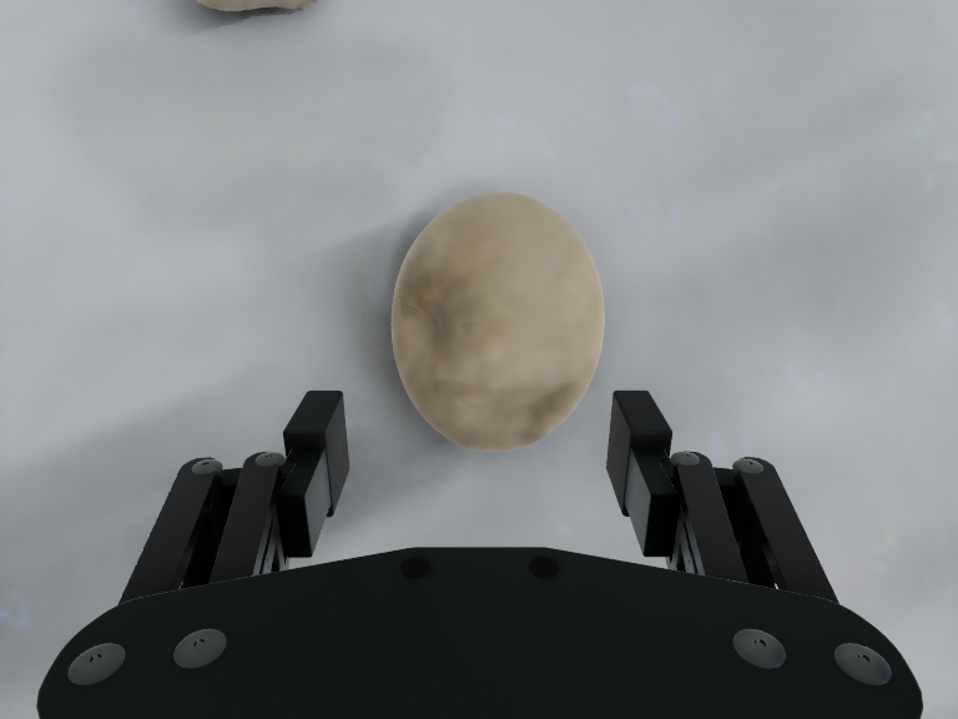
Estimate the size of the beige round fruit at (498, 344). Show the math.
Real span: about 6.1 cm
Endpoints: (498, 192), (498, 451)
Span in the image = 451 - 192 = 259 px
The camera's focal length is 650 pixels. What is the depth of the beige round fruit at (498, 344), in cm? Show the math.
Depth = focal length * real span / span in the image = 650 * 6.1 / 259 = 15.3 cm
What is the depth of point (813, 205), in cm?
21.5
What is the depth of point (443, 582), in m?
0.079
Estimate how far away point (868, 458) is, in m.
0.214
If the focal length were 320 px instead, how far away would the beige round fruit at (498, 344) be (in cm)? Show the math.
Depth = focal length * real span / span in the image = 320 * 6.1 / 259 = 7.5 cm
